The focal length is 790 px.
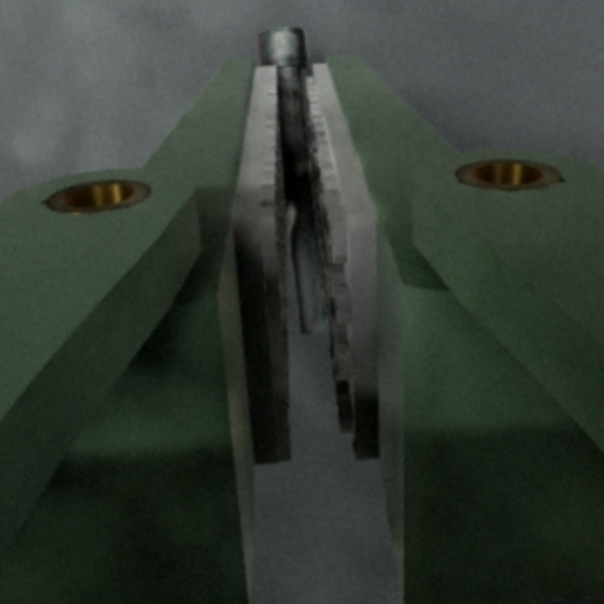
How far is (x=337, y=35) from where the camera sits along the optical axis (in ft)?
0.47

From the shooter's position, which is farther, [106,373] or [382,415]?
[382,415]

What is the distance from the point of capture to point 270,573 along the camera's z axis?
153 millimetres

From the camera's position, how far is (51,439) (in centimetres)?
2.9

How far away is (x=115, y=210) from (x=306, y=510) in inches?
4.65

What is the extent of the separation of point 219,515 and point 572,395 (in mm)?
26

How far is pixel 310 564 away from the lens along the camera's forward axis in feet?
0.50

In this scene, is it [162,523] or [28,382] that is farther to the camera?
[162,523]

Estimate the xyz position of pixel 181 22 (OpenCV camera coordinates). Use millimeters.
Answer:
(-22, -51, 143)

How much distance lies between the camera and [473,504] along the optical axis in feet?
0.16

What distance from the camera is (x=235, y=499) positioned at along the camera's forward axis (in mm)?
50

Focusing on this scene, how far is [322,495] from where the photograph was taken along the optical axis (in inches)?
5.97

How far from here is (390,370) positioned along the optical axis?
5.3 centimetres

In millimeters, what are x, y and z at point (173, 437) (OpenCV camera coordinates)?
(-7, 8, 46)

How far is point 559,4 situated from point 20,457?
5.57 inches

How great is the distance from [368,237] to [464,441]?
0.02m

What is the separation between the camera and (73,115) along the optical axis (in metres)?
0.14

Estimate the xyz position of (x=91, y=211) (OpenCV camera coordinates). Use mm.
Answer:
(-11, -5, 43)
